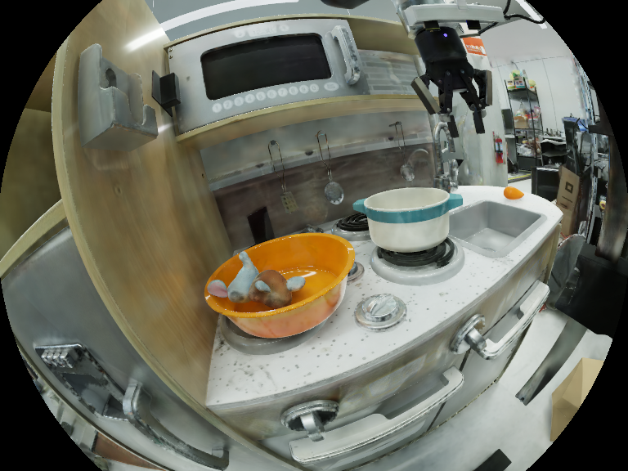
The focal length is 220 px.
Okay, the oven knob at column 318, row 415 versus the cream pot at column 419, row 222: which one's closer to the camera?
the oven knob
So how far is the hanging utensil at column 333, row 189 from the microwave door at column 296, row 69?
~24.2 cm
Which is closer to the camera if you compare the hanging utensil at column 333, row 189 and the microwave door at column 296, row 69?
the microwave door
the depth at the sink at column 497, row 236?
~37.0 cm
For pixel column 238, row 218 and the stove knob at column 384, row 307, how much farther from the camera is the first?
~27.0 cm
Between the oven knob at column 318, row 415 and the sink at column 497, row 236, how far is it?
~49.2 cm
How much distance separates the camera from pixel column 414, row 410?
~18.3 cm
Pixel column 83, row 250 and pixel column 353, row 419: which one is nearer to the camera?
pixel column 83, row 250
